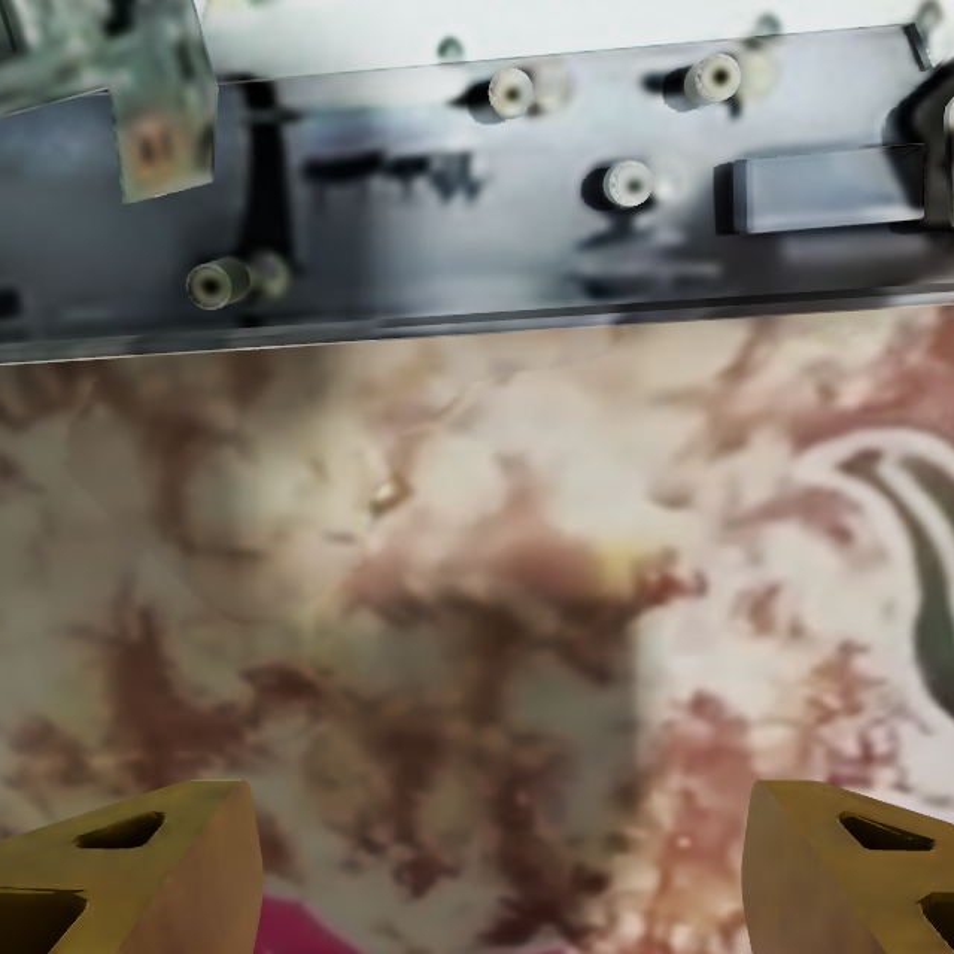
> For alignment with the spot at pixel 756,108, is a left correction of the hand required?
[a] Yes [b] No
b
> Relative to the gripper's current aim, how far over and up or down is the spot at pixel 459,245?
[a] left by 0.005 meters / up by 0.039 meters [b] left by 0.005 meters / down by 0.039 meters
a
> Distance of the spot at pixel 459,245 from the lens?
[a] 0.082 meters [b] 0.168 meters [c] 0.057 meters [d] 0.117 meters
d
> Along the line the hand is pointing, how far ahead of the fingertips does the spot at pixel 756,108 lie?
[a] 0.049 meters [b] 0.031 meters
a
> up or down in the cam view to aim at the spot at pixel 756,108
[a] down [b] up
b
